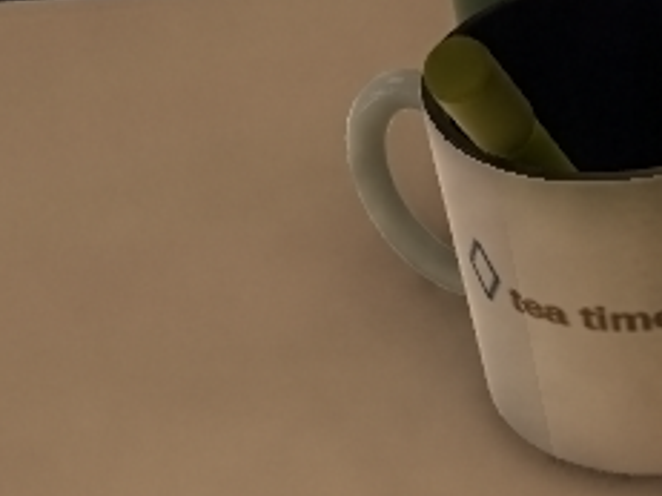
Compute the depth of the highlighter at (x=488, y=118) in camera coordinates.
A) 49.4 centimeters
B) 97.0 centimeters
A
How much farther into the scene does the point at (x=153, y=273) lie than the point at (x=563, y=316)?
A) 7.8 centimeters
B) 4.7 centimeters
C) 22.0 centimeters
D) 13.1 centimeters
D
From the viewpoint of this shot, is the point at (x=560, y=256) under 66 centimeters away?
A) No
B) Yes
B
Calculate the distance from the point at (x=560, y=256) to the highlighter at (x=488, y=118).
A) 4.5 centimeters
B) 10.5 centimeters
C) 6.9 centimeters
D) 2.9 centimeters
A
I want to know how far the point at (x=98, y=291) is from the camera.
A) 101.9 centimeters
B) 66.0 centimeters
B
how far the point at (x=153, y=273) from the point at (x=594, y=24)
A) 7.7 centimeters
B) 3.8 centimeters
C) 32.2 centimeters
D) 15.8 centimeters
D
